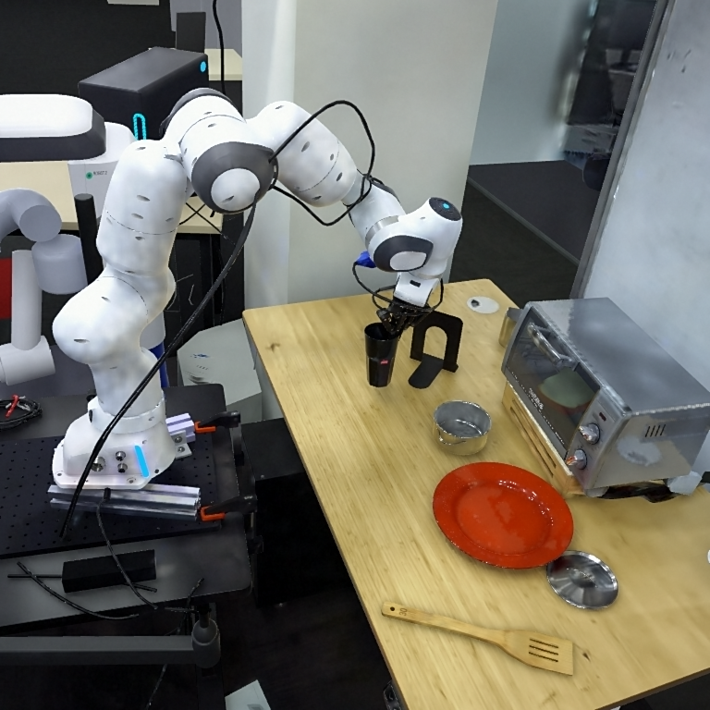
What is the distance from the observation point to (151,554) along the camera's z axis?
1200mm

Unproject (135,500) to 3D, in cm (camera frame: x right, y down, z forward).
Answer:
(-40.3, 26.7, 127.3)

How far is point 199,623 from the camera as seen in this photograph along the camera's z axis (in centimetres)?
84.6

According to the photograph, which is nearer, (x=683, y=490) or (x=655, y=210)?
(x=683, y=490)

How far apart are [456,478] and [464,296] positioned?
2.499 ft

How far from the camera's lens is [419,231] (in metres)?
1.24

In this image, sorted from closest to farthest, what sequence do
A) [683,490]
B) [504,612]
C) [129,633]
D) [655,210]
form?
[504,612], [683,490], [655,210], [129,633]

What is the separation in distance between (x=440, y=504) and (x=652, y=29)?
3.975ft

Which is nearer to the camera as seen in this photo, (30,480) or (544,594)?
(544,594)

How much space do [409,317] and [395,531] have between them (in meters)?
0.45

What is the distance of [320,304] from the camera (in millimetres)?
1893

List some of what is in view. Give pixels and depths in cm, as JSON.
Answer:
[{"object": "grey toaster oven", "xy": [599, 399], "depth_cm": 123.5}, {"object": "wooden stand", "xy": [532, 433], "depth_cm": 143.9}, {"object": "black cup", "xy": [378, 366], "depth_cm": 149.8}, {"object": "red plate", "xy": [533, 512], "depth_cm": 130.5}, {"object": "small power supply", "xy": [79, 577], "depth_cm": 115.1}, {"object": "black bookend", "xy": [446, 324], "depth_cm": 160.3}]

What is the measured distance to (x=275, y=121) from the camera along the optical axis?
0.99 m

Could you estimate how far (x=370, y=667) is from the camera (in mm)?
1883

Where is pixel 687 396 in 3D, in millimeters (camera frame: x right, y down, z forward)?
(589, 73, 1227)

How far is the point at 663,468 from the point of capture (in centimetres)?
128.2

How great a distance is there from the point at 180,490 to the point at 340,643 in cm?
88.8

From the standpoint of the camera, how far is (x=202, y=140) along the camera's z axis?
94.6cm
